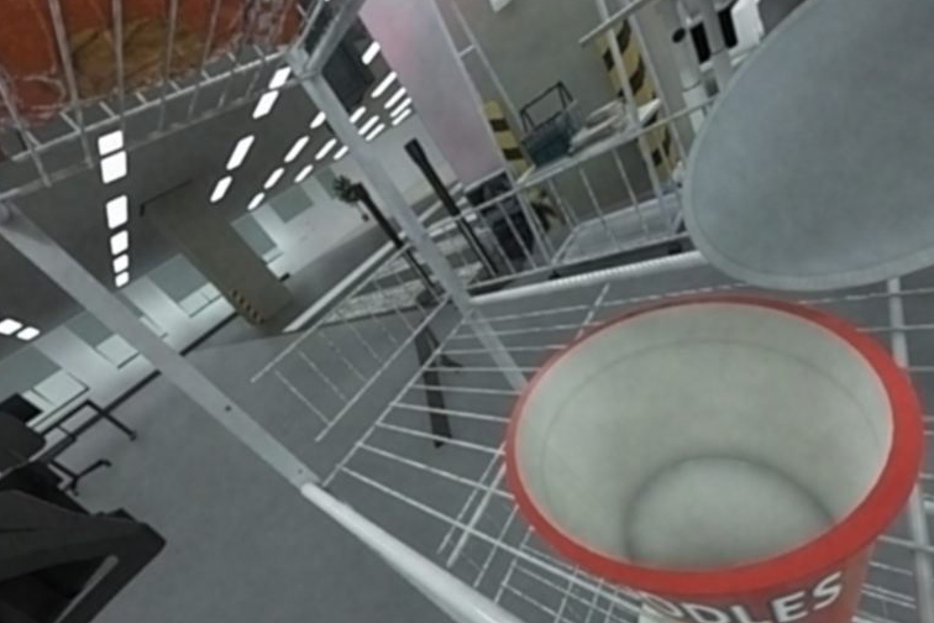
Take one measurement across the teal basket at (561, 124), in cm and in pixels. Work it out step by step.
Physical size ≈ 25.9 cm
Opposite edges: (523, 145), (578, 106)
Size in pixels = √((578 - 523)² + (145 - 106)²) = 67 px
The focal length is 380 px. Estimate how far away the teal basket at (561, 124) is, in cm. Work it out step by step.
Depth = focal length × physical size / size in pixels = 380 × 25.9 / 67 = 146.9 cm
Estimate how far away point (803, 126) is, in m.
0.112
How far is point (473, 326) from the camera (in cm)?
46.2
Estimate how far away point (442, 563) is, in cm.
90.4
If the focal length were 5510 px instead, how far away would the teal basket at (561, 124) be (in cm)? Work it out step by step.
Depth = focal length × physical size / size in pixels = 5510 × 25.9 / 67 = 2130.0 cm
